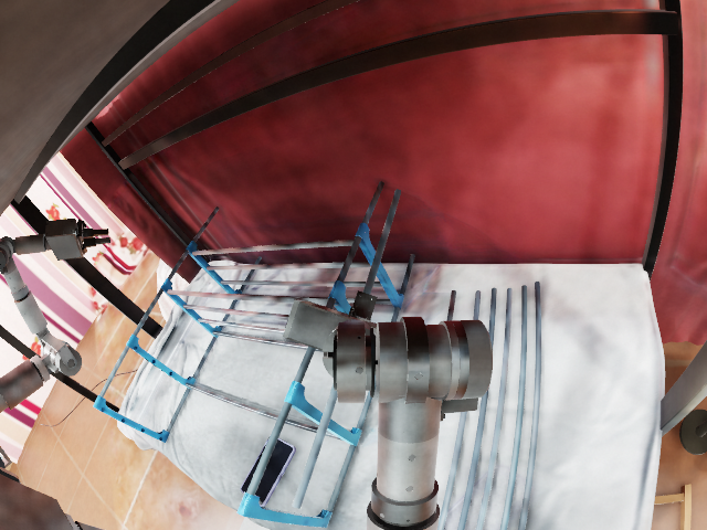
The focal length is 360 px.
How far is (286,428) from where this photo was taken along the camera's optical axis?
760mm

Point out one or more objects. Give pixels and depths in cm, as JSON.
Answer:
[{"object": "rod", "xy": [484, 499], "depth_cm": 48.9}, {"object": "wrinkled cloth", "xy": [602, 306], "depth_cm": 62.5}]

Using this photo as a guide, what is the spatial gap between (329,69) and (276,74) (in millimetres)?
155

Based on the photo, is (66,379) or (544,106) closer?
(544,106)

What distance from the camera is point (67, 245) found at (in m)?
0.723

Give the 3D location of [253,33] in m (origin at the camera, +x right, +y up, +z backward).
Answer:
(-0.193, 0.447, -0.580)

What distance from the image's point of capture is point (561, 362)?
600 mm

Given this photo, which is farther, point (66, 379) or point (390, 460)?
point (66, 379)

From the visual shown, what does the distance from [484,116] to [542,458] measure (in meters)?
0.609

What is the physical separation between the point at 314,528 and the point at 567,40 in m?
0.961

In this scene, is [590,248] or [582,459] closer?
[582,459]

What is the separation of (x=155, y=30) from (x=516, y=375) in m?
0.748

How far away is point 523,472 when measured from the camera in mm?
503

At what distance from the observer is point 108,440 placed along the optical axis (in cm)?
158.9

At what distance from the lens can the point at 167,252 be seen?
128.4cm

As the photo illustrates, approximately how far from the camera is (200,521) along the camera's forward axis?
3.581 ft

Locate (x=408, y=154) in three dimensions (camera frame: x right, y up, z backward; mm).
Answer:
(111, 225, -704)

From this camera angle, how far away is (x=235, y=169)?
3.037ft
